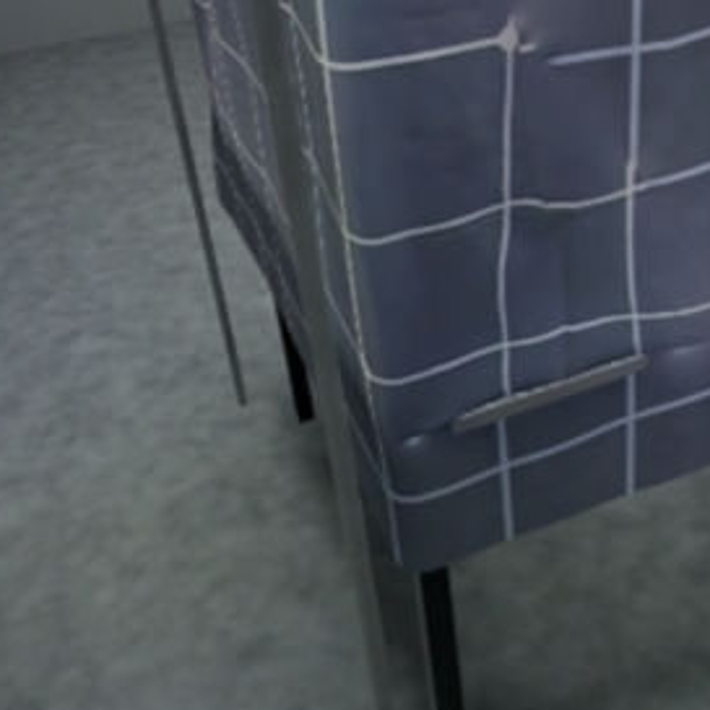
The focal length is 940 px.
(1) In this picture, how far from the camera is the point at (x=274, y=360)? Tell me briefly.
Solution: Around 2.35 m.
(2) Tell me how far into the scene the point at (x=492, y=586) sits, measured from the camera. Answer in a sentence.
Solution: I'd say 1.75 m.
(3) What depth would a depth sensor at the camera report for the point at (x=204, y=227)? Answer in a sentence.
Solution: It's 1.94 m away.
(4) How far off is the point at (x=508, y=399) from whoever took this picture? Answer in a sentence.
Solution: The camera is 1.00 m from the point at (x=508, y=399).
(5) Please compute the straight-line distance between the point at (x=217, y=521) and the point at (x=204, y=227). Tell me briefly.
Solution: Best guess: 0.57 m.
